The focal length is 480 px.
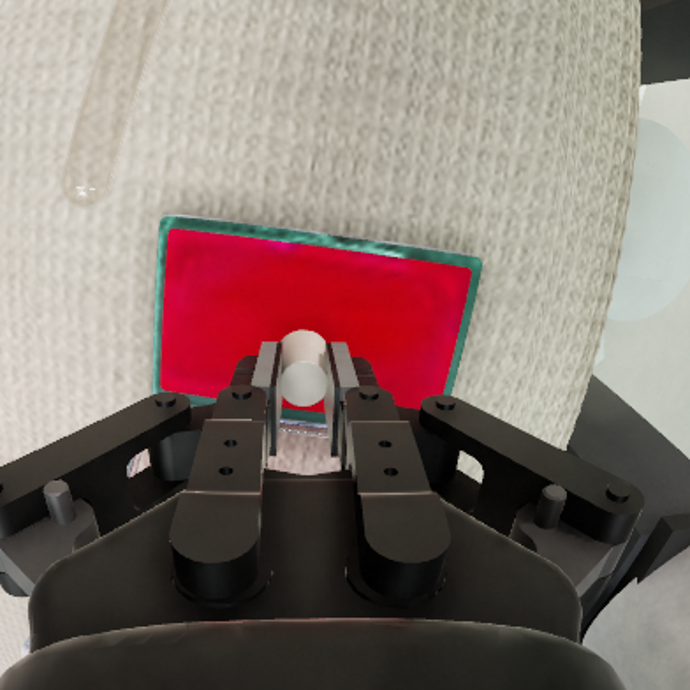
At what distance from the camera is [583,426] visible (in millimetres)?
409

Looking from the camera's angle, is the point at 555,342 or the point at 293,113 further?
the point at 555,342

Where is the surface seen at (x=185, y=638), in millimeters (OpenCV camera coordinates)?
(-10, 21, 28)

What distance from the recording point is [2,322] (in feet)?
0.58

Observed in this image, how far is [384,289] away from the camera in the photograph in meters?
0.18

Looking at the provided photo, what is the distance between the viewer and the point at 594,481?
0.278ft

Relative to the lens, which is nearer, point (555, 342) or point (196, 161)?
point (196, 161)

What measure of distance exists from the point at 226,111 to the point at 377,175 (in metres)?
0.06

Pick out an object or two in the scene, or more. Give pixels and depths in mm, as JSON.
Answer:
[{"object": "small white cylinder", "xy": [308, 363], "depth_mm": 150}]

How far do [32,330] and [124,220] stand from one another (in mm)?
69

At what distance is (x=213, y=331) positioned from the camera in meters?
0.18

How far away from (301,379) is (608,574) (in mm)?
104

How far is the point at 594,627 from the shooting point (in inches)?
10.96

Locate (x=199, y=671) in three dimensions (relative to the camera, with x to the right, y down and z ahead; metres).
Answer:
(-0.008, 0.021, 0.025)

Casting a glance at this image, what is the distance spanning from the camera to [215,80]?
0.497 feet

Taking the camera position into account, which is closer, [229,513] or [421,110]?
[229,513]

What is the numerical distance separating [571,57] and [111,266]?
209 mm

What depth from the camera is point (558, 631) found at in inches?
2.13
